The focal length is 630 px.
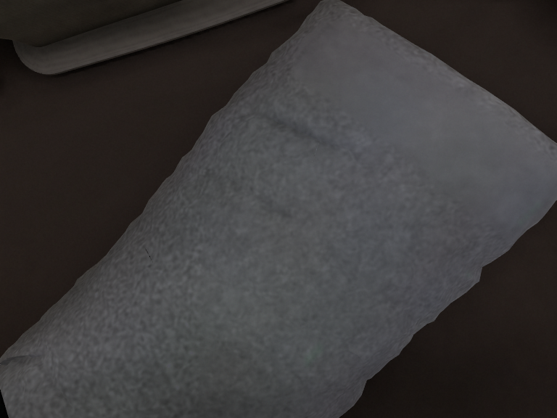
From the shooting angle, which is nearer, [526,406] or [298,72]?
[298,72]

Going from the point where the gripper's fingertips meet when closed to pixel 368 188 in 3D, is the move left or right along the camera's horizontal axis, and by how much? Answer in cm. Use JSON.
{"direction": "right", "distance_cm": 1.8}

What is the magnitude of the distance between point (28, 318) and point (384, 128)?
0.558 ft

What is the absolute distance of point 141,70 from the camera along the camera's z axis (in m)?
0.24

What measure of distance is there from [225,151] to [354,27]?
4.2 centimetres

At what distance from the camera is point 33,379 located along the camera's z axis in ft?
0.53

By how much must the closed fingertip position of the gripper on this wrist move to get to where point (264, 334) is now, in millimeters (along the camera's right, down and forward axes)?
(-6, 3, 42)

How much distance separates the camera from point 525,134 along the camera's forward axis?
0.457 feet

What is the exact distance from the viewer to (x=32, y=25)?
21.1cm

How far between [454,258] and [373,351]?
0.03 m

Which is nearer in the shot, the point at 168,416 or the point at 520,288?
the point at 168,416

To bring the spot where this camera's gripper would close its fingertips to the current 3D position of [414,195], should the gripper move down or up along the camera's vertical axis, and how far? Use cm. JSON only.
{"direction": "up", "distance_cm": 3.0}

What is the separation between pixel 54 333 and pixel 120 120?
3.89 inches

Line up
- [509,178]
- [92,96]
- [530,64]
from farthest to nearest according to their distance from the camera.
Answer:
[92,96] → [530,64] → [509,178]

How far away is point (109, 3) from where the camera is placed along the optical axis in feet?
0.70

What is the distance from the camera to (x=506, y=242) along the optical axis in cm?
15.5

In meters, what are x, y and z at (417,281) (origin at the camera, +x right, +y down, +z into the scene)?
(0.033, 0.017, 0.149)

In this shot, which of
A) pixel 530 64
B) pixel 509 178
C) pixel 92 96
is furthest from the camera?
pixel 92 96

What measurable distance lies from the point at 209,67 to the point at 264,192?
0.10 metres

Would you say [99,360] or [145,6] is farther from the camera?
[145,6]

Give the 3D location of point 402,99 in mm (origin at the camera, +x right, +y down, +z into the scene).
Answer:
(28, -25, 141)

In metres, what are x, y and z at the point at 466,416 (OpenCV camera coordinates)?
(0.066, 0.072, 0.220)

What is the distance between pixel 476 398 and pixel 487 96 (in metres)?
0.12

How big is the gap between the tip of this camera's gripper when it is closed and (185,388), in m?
0.05

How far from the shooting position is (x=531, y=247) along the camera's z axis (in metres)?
0.22

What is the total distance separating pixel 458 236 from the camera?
0.15 metres

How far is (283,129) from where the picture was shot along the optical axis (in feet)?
0.49
